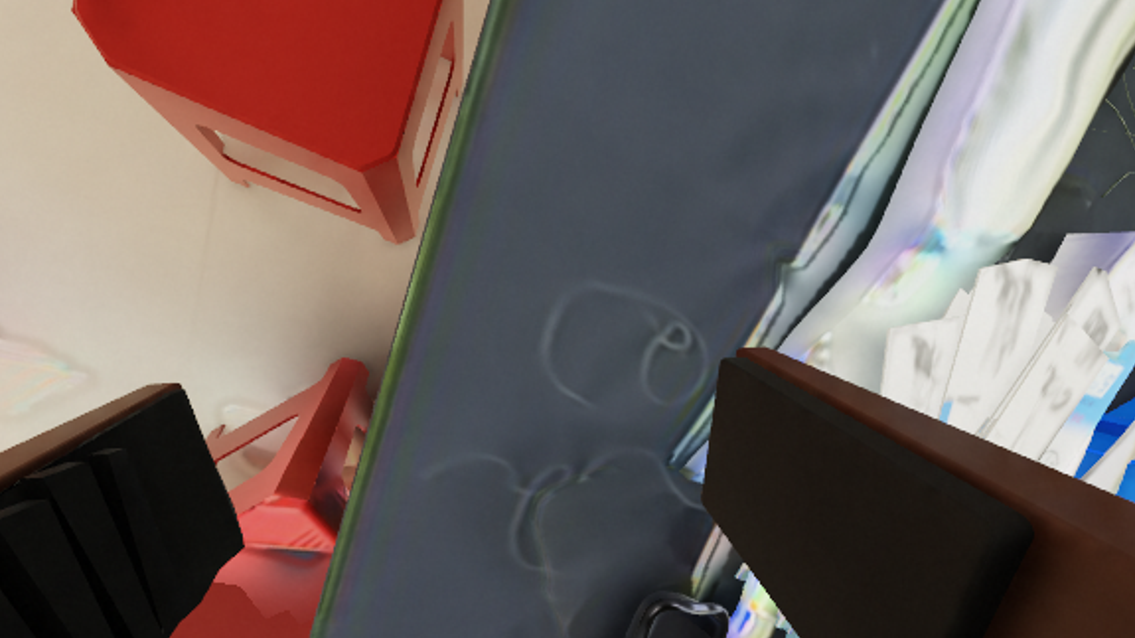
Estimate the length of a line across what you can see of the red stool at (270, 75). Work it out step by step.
Physical size: about 41.8 cm
Opposite edges: (118, 75), (463, 75)
Size in pixels = 463 - 118 = 345 px
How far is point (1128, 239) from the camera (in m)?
0.22
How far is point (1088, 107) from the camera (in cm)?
19.0
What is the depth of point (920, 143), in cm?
20.6
